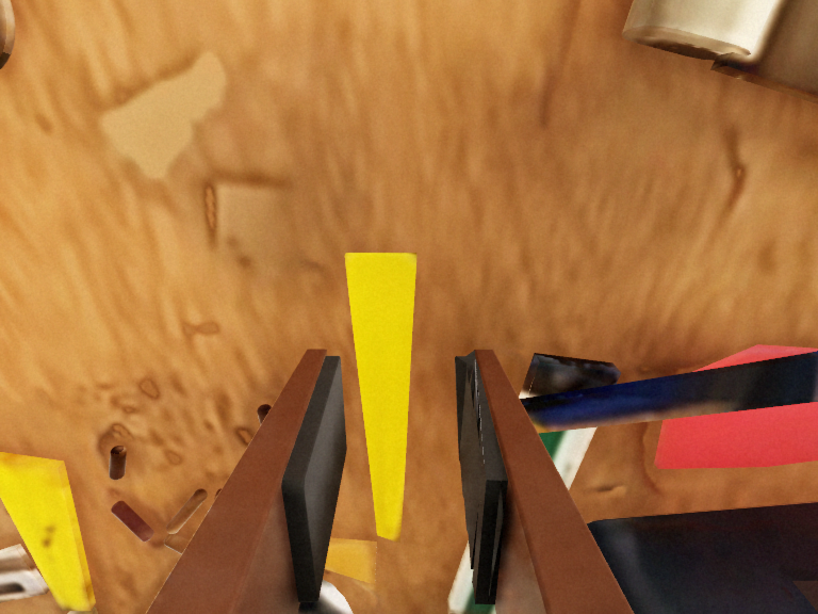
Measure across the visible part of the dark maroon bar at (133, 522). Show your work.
True size ≈ 1.4 cm
Opposite edges: (114, 504), (150, 538)
Size in pixels = √((150 − 114)² + (538 − 504)²) = 50 px
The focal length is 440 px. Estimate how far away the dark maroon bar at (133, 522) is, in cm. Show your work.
Distance = focal length × true size / size in pixels = 440 × 1.4 / 50 = 12.3 cm
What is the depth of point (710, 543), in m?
0.106
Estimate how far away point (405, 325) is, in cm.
9.8
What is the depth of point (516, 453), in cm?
6.3
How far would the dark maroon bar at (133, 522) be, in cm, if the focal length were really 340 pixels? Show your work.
Distance = focal length × true size / size in pixels = 340 × 1.4 / 50 = 9.5 cm
